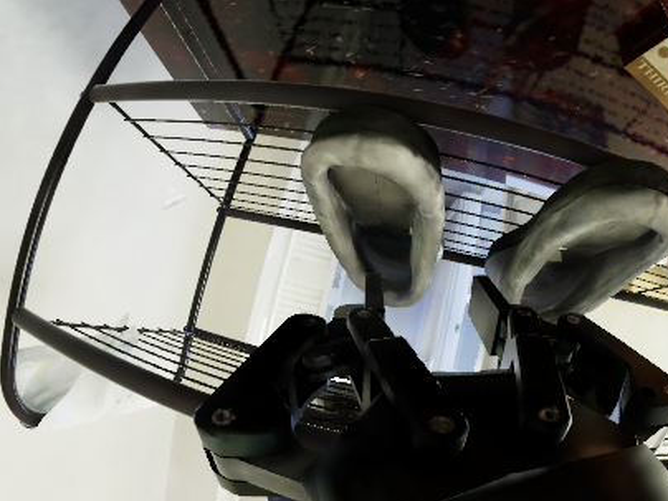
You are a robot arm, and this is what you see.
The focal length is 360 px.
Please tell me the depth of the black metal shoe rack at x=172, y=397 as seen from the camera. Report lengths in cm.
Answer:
Approximately 15.6 centimeters.
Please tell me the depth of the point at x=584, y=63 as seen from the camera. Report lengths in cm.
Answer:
Approximately 23.0 centimeters.
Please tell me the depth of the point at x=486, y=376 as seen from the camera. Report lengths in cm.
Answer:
Approximately 8.7 centimeters.
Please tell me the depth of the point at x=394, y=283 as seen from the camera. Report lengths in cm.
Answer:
Approximately 30.7 centimeters.
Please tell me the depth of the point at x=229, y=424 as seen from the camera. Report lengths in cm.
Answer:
Approximately 7.3 centimeters.
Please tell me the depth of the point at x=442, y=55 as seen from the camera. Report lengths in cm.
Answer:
Approximately 29.1 centimeters.
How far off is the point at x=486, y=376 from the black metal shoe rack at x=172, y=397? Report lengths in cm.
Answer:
Approximately 14.5 centimeters.
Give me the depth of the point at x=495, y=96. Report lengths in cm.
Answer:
Approximately 32.2 centimeters.
